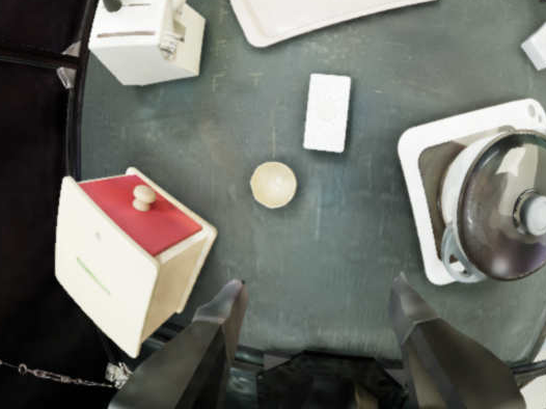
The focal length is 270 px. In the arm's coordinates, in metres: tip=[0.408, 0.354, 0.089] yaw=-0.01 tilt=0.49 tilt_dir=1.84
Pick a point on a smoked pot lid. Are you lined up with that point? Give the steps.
Smoked pot lid: pixel (514, 191)
Where the gripper would land: (335, 211)
Error right in the image ≈ 0.130 m
Error up in the image ≈ 0.038 m
Image right, in the arm's axes = (cos(yaw), sin(yaw)) = (cos(-0.01), sin(-0.01)) = (1.000, -0.010)
Image up, in the arm's axes = (-sin(yaw), cos(yaw)) = (0.010, 1.000)
Move = error right · image right + error up · image up = 0.130 · (1.000, -0.010) + 0.038 · (0.010, 1.000) = (0.130, 0.037) m
New position = tip + move = (0.408, 0.354) + (0.130, 0.037) = (0.538, 0.391) m
Distance to move = √(0.130² + 0.037²) = 0.135 m
Lined up (within 0.02 m)? 0.135 ≥ 0.02, so no
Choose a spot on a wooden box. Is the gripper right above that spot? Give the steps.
Wooden box: pixel (106, 243)
Where the gripper would land: (335, 211)
Error right in the image ≈ -0.191 m
Error up in the image ≈ -0.013 m
Image right, in the arm's axes = (cos(yaw), sin(yaw)) = (cos(-0.01), sin(-0.01)) = (1.000, -0.010)
Image up, in the arm's axes = (-sin(yaw), cos(yaw)) = (0.010, 1.000)
Move = error right · image right + error up · image up = -0.191 · (1.000, -0.010) + (-0.013) · (0.010, 1.000) = (-0.191, -0.011) m
New position = tip + move = (0.408, 0.354) + (-0.191, -0.011) = (0.217, 0.343) m
Distance to move = √((-0.191)² + (-0.011)²) = 0.191 m
Lined up (within 0.02 m)? 0.191 ≥ 0.02, so no
